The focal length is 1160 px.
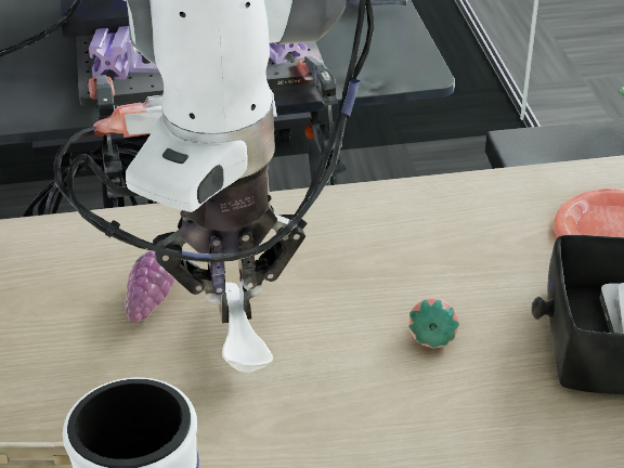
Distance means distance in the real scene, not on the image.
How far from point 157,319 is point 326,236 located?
20.2 centimetres

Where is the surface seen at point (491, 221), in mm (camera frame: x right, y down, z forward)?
(187, -13, 1208)

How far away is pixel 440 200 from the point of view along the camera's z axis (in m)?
1.237

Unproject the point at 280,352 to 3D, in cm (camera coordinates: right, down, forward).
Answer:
(-2.9, 10.8, 105.8)

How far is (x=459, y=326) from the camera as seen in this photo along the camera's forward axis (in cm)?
108.2

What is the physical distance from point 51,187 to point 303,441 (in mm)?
625

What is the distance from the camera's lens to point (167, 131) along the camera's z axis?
91.4cm

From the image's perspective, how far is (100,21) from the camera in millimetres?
1432

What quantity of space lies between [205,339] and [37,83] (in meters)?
0.530

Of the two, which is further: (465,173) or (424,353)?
(465,173)

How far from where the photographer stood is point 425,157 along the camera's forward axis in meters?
2.629

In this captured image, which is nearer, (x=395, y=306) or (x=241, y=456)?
(x=241, y=456)

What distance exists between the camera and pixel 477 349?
1.058 meters

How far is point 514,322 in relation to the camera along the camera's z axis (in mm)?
1086

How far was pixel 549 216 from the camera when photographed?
47.80 inches

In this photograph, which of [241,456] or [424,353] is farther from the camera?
[424,353]

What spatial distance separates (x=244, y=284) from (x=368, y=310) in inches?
5.40
